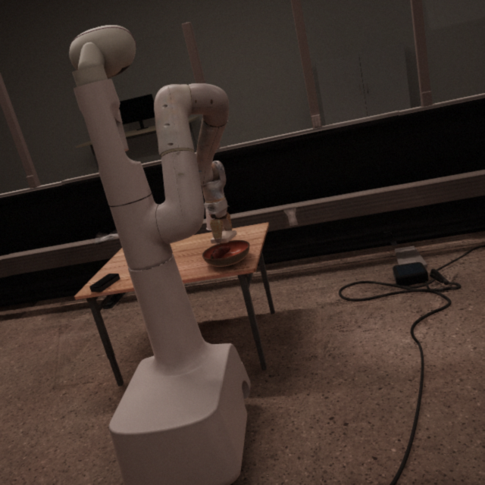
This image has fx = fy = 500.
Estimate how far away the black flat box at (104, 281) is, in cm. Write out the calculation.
Actual size ≈ 14.1 cm
Edges: (91, 291), (118, 273)
Size in pixels = √((118 − 91)² + (291 − 273)²) = 32 px
Distance = focal length × actual size ÷ size in pixels = 500 × 14.1 ÷ 32 = 220.3 cm
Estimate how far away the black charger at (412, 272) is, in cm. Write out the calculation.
Actual size ≈ 16.7 cm
Edges: (393, 275), (426, 270)
Size in pixels = √((426 − 393)² + (275 − 270)²) = 33 px
Distance = focal length × actual size ÷ size in pixels = 500 × 16.7 ÷ 33 = 253.0 cm
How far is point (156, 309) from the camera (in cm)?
162.6
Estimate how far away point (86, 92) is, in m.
1.436
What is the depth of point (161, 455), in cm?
143.8
